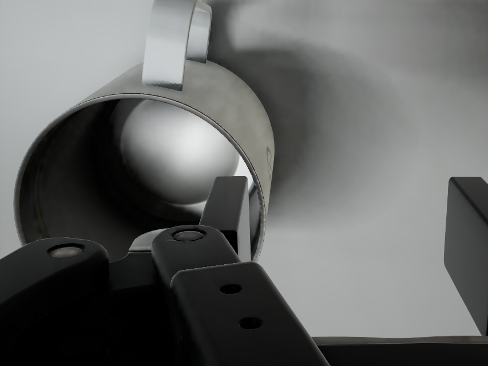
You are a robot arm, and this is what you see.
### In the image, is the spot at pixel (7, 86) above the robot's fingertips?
Yes.

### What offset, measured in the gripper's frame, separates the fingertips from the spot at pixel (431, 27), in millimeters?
Estimate: 48 millimeters right, 29 millimeters up and 163 millimeters forward.

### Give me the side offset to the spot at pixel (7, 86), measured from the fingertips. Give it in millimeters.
141 millimeters left, approximately.

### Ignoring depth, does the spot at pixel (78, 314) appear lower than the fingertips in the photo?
Yes.

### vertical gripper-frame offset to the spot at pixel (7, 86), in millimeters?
Just 3 millimeters up.

